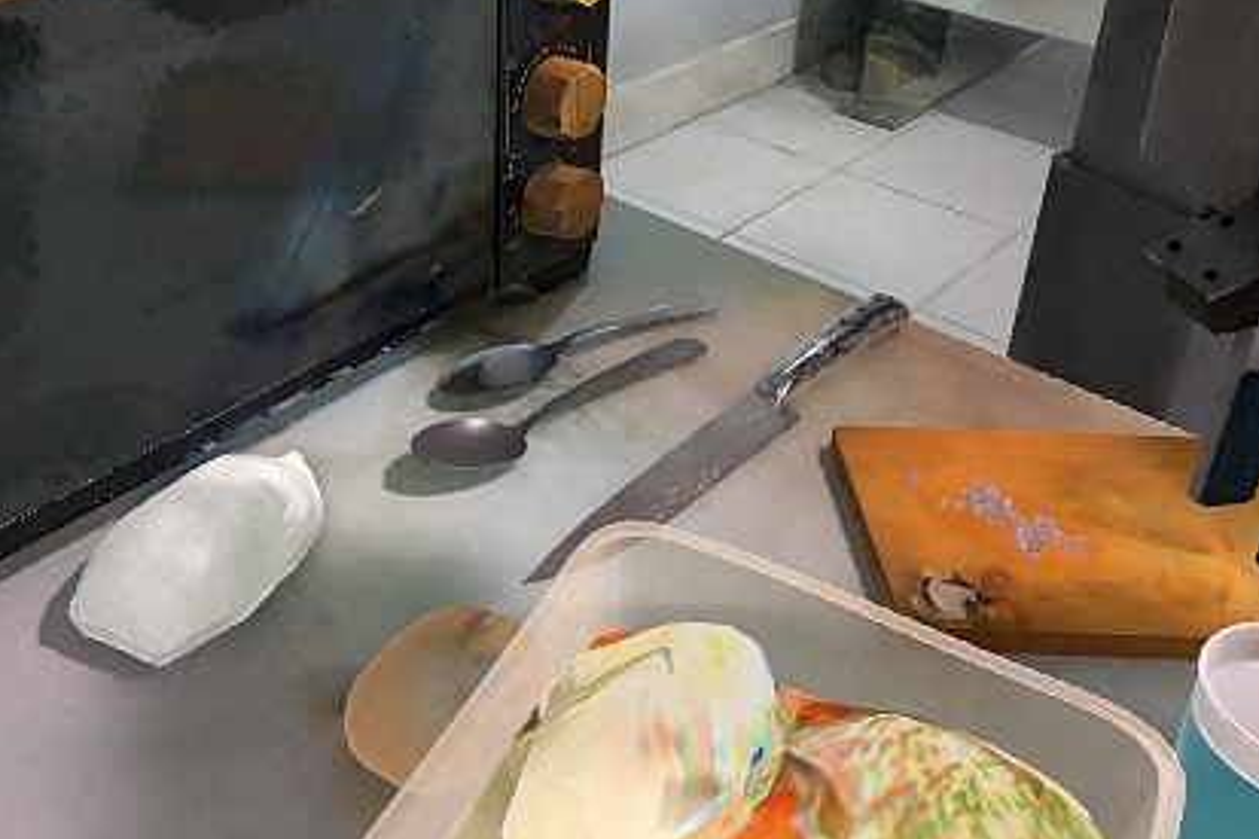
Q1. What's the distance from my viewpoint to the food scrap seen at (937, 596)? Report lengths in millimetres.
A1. 559 millimetres

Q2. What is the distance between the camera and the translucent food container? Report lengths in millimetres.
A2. 485 millimetres

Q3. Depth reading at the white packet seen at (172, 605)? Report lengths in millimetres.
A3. 546 millimetres

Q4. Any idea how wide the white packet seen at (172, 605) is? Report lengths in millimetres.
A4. 67 millimetres

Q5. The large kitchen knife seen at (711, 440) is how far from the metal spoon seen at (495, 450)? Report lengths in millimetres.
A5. 107 millimetres

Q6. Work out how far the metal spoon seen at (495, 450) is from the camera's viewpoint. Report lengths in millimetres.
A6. 675 millimetres

